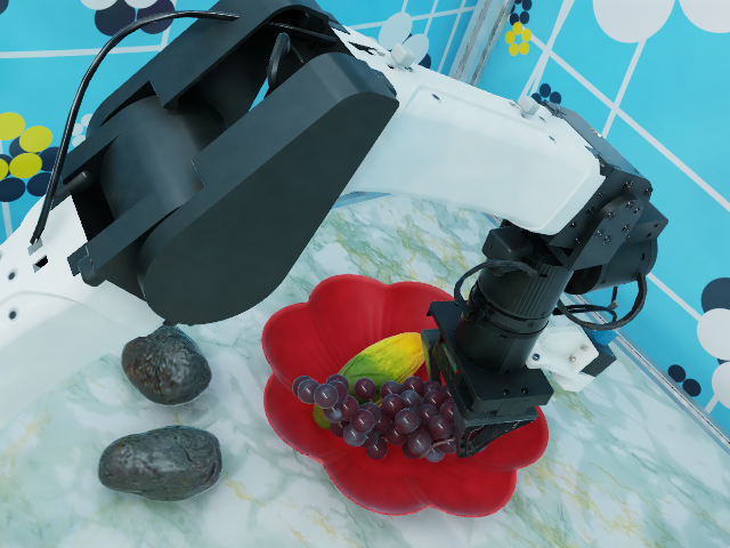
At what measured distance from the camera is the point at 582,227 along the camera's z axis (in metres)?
0.435

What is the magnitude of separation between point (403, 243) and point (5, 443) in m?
0.457

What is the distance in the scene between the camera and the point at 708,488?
70.7 cm

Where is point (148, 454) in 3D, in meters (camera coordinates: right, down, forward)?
(-0.151, 0.126, 0.519)

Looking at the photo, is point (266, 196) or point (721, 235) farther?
point (721, 235)

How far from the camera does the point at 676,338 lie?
814 mm

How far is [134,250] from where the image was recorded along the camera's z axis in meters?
0.281

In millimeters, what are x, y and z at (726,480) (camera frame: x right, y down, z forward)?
(351, 200, 721)

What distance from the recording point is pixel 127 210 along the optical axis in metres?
0.292

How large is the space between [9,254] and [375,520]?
1.231 feet

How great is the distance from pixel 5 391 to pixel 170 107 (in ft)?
0.465

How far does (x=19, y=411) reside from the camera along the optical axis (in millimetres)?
336

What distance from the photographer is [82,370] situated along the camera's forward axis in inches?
23.93

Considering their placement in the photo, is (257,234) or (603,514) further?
(603,514)

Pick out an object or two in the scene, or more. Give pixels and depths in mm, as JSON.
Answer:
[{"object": "dark fruit", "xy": [172, 355], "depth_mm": 577}]

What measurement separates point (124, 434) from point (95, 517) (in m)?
0.071

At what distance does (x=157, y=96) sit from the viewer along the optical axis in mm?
304

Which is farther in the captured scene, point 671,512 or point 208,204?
point 671,512
